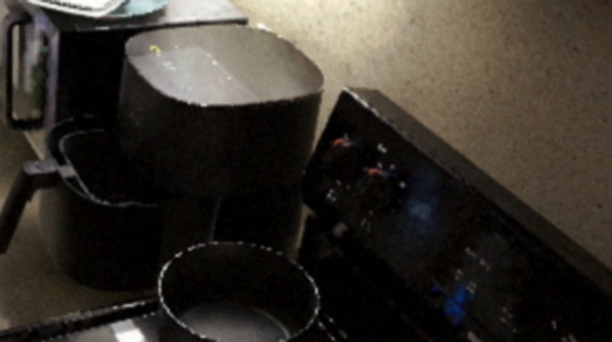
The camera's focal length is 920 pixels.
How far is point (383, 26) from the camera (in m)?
1.274
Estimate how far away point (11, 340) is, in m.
1.091
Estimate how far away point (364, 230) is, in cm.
113.6
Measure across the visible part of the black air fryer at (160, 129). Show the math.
Real size ~ 39.5 cm
Endpoints: (134, 291), (178, 27)
Size in the image = sqrt((178 - 134)**2 + (291 - 27)**2) = 268 px
